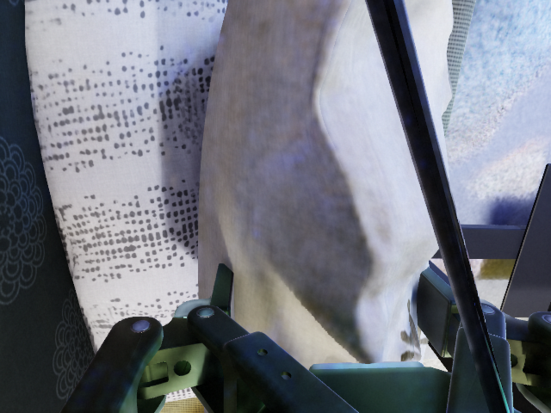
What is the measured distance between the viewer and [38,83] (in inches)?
12.17

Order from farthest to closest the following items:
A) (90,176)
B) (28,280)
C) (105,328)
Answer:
(105,328)
(90,176)
(28,280)

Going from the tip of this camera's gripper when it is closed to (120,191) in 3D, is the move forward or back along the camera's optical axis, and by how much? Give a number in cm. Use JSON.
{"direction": "forward", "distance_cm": 16.8}

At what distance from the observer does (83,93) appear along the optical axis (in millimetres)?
310

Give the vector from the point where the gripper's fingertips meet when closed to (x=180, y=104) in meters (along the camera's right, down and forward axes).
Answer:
(-0.108, -0.126, 0.162)

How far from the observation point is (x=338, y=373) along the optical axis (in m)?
0.090

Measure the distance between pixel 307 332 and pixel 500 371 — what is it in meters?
0.057

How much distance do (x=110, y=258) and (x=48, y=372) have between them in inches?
4.28

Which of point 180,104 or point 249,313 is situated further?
point 180,104

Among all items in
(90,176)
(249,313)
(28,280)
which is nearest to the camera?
(249,313)

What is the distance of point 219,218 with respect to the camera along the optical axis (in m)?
0.154

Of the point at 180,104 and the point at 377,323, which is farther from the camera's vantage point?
the point at 180,104

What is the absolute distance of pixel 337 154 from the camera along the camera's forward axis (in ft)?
0.297

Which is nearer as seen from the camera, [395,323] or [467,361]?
[467,361]

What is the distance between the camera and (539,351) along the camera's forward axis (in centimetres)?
11.0

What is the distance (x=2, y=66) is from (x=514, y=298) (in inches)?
46.19

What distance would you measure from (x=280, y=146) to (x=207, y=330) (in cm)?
5.6

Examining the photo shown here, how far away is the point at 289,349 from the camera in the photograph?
0.129 m

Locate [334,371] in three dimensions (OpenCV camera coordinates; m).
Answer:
(0.015, 0.042, 0.091)

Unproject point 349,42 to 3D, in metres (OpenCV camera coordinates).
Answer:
(0.018, -0.040, 0.087)

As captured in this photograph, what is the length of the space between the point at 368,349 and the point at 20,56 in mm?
320

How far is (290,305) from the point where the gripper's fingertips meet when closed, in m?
0.048

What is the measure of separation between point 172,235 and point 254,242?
0.249 meters

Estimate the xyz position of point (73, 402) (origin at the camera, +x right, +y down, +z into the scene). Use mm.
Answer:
(-43, 42, 76)

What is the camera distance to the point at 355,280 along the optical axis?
0.341 ft

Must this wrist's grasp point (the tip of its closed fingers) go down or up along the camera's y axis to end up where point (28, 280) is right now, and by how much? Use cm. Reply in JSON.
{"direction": "down", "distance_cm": 2.5}

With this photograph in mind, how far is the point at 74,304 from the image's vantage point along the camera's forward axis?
13.80 inches
